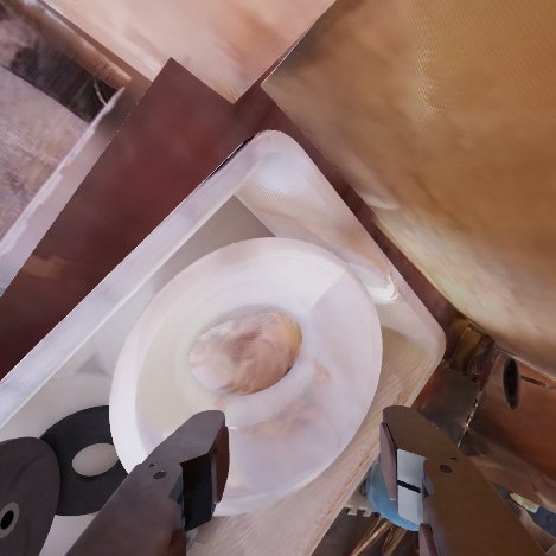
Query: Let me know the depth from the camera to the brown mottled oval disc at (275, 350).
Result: Roughly 18.4 inches
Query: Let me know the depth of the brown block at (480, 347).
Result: Roughly 35.1 inches
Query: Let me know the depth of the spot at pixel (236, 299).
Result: Roughly 17.7 inches
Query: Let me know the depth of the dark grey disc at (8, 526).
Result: Roughly 12.4 inches
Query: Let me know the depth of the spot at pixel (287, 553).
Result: Roughly 15.9 inches
